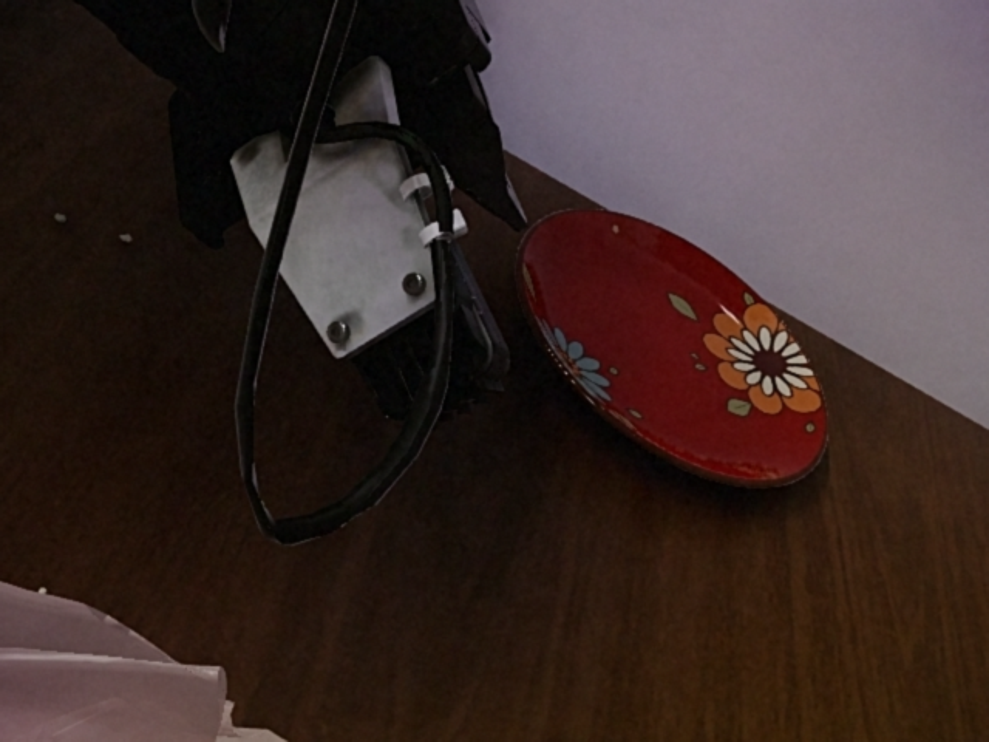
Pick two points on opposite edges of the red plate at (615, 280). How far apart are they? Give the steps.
Real size ≈ 15.9 cm
Edge pixels: (527, 232), (817, 464)
Apparent size = sqrt((817 - 527)^2 + (464 - 232)^2) = 371 px
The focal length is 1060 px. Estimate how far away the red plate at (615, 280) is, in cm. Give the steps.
Distance from the camera = focal length * real size / apparent size = 1060 * 15.9 / 371 = 45.4 cm
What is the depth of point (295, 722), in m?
0.28
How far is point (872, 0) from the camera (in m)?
0.53
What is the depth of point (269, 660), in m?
0.29
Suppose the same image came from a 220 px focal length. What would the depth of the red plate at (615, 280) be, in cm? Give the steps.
Distance from the camera = focal length * real size / apparent size = 220 * 15.9 / 371 = 9.4 cm
